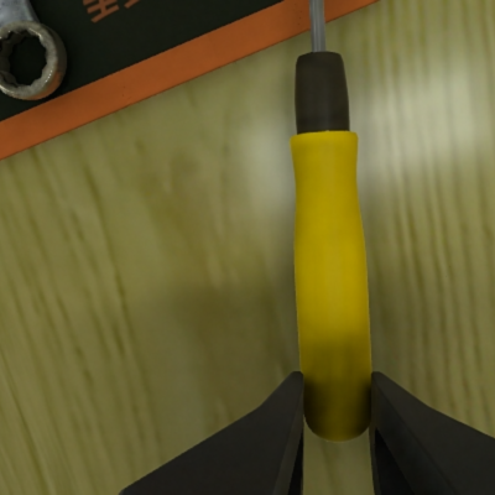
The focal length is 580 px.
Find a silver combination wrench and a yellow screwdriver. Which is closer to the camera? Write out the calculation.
Silver combination wrench: at (14, 16), depth ≈ 16.2 cm
Yellow screwdriver: at (334, 288), depth ≈ 13.2 cm
Compare the depths: 13.2 < 16.2
Closer to the camera: yellow screwdriver
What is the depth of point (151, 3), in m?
0.168
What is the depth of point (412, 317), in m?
0.188
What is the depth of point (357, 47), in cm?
17.2
